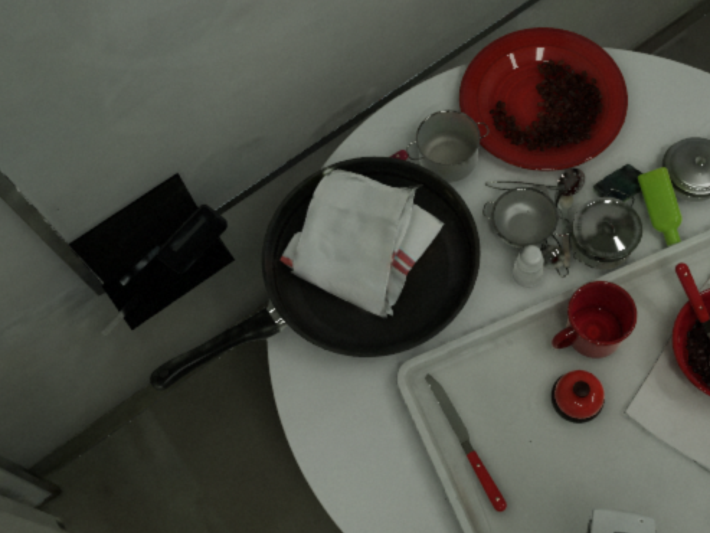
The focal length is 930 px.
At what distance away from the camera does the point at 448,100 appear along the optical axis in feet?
4.862

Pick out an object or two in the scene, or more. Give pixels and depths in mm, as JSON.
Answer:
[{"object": "red cup", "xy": [586, 324], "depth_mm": 1303}, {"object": "white towel", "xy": [376, 221], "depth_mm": 1298}, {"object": "red plate", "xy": [511, 55], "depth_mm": 1486}, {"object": "red kitchen timer", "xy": [569, 389], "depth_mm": 1232}]

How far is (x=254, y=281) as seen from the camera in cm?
194.0

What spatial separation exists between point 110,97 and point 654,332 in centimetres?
80.9

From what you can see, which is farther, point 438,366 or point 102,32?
point 438,366

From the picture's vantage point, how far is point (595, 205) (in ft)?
4.391

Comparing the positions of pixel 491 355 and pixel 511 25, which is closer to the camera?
pixel 491 355

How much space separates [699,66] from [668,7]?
201 mm

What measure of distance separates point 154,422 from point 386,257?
990 mm

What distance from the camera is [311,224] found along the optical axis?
52.62 inches

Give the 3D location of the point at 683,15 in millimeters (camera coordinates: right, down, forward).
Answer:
(803, -615, 2256)

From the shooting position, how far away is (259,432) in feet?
6.707

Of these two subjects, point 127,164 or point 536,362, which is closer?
point 536,362

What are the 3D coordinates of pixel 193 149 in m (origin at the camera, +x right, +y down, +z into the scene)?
(-0.249, -0.181, 1.453)

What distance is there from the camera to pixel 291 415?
1.303 meters

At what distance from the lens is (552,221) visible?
4.451 ft

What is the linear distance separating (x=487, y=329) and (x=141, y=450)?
1.051m

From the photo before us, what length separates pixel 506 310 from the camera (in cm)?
133.2
